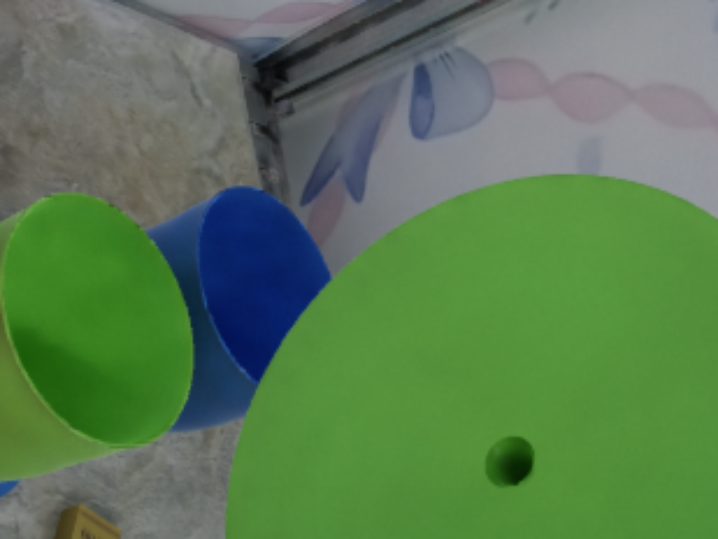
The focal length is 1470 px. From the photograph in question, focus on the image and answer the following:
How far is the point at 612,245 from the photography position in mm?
178

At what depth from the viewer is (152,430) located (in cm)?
47.1

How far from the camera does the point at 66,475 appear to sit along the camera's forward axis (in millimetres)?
662

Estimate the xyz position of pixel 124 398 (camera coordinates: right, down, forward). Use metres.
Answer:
(-0.078, 0.043, 0.500)

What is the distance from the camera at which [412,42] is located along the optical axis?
906mm

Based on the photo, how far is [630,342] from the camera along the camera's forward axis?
0.563ft

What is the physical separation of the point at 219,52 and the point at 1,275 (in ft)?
1.513

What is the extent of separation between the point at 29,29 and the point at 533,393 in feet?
1.988

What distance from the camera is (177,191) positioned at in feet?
2.607

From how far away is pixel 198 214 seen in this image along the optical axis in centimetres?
52.5

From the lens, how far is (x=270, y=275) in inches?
23.08

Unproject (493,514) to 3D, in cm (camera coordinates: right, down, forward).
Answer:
(1.6, 2.8, 17.2)

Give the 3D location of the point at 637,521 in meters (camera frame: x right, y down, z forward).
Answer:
(0.030, 0.027, 0.161)

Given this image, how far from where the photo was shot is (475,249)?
0.616 feet

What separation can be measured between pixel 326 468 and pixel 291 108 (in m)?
0.751

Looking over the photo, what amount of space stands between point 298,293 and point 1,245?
0.165 metres
